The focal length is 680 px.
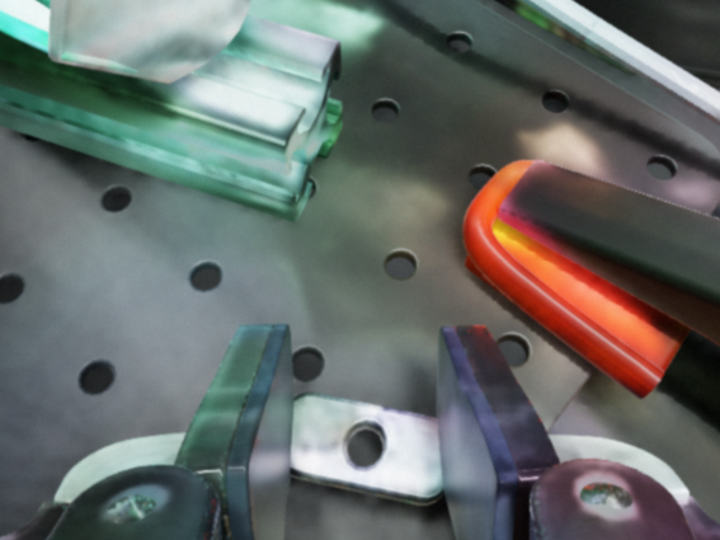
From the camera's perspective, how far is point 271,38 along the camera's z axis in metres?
0.117

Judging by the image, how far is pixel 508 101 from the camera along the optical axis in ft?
0.468

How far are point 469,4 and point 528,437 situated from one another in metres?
0.117

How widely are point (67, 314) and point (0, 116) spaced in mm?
45

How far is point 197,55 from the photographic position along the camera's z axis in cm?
10.2

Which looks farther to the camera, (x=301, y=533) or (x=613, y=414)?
(x=613, y=414)

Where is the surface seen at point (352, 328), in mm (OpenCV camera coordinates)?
(-1, 10, 120)

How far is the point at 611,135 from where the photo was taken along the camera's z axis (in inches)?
5.47

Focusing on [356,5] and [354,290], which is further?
[356,5]

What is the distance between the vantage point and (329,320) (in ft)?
0.397

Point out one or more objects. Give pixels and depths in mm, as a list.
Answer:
- metal slide nut [399, 477]: 95 mm

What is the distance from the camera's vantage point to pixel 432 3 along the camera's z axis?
15.5 centimetres

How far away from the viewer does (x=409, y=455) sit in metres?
0.097

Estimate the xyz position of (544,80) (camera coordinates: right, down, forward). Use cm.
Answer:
(4.0, -4.1, 14.5)

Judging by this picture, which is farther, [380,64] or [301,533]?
[380,64]

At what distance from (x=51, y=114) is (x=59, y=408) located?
5.6cm

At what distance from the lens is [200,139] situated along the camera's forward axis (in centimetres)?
11.5

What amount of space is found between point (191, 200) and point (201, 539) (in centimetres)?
9.1
